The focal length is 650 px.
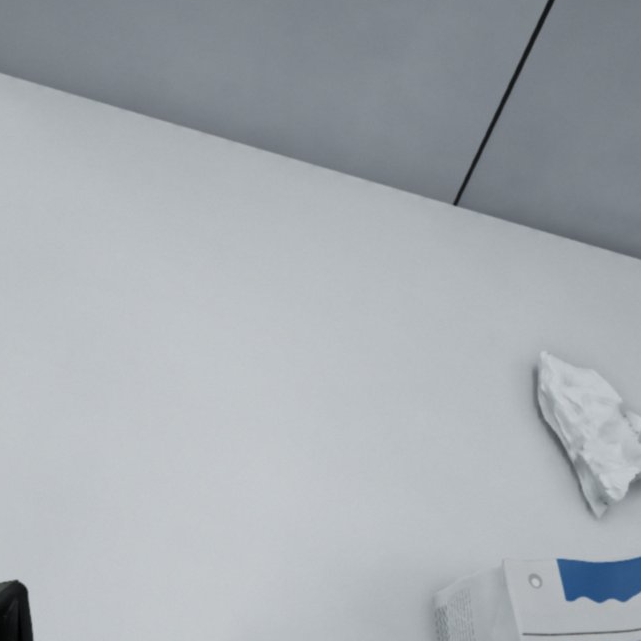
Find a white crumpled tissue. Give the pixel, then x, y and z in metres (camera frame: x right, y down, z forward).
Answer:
(562, 392), at (0.141, 0.042, 0.373)

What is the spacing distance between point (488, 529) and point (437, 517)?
0.096 ft

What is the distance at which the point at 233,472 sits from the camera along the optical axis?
0.357 meters

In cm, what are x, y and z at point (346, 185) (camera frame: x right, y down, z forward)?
(1.9, -9.6, 46.8)

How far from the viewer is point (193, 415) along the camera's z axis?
371 millimetres

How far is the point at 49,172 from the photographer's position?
0.445m

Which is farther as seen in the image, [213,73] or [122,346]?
[213,73]

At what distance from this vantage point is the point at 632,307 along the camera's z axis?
1.450 feet

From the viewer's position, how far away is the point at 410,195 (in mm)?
470

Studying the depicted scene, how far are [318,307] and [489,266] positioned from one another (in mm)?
125

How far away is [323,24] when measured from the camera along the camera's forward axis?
38.0cm

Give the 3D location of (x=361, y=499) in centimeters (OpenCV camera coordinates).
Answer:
(2.3, 9.9, 35.7)

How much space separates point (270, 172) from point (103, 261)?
0.131 meters

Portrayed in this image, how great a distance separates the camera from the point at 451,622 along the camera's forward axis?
0.982 feet

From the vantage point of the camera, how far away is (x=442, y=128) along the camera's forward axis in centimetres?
41.7

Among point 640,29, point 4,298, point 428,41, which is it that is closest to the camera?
point 640,29

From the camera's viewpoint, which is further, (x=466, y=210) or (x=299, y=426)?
(x=466, y=210)

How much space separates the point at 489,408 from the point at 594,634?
0.171 meters
